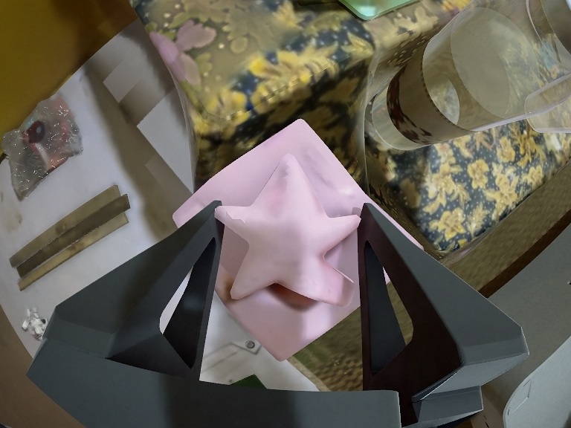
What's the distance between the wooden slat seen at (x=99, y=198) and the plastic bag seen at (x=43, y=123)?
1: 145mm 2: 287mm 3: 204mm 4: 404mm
3
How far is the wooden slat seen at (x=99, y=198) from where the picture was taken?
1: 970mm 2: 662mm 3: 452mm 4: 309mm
3
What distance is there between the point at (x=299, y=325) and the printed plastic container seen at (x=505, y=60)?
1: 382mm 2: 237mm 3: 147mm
3
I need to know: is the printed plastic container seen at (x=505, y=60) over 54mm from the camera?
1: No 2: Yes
2
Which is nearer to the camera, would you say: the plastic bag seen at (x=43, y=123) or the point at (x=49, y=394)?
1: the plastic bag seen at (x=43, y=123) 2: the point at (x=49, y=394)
2
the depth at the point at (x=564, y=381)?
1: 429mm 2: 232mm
2
